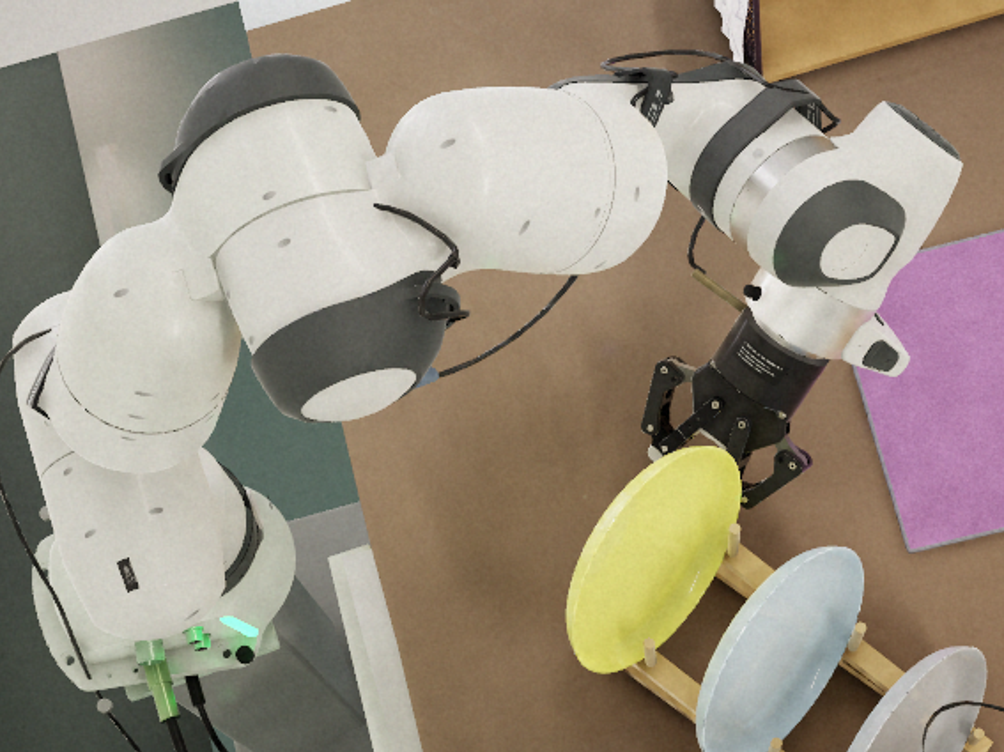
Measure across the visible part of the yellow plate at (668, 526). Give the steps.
True size ≈ 18.5 cm
Opposite edges: (580, 663), (723, 449)
Size in the image = sqrt((723 - 580)^2 + (663 - 449)^2) = 257 px
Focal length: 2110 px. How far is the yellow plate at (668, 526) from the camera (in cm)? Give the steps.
Depth = focal length * true size / size in the image = 2110 * 18.5 / 257 = 151.9 cm
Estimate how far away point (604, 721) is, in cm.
164.7
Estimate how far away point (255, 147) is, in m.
1.188
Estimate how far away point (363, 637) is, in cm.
168.2
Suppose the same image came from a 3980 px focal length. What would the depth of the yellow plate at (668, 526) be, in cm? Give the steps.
Depth = focal length * true size / size in the image = 3980 * 18.5 / 257 = 286.5 cm
